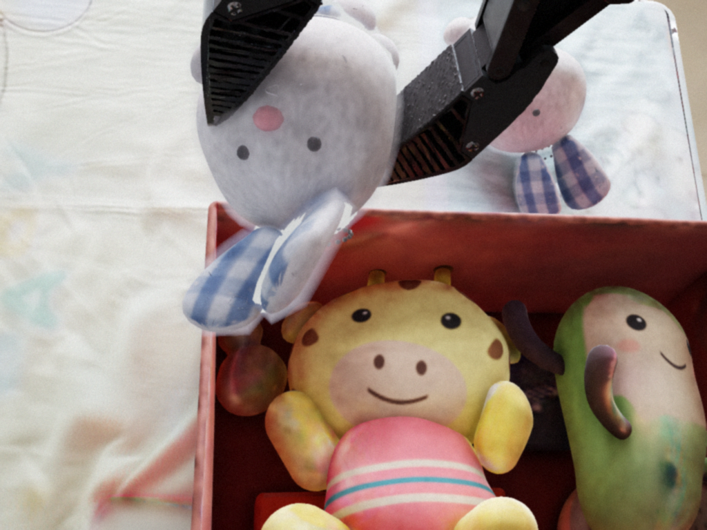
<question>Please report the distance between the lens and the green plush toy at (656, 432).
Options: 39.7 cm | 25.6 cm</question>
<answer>39.7 cm</answer>
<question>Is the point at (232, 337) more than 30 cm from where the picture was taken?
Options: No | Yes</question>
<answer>Yes</answer>
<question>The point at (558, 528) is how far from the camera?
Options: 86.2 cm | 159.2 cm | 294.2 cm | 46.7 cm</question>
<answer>46.7 cm</answer>
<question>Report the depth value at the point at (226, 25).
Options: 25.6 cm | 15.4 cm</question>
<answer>25.6 cm</answer>
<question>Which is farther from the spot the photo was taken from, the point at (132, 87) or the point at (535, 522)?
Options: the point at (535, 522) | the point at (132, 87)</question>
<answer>the point at (132, 87)</answer>
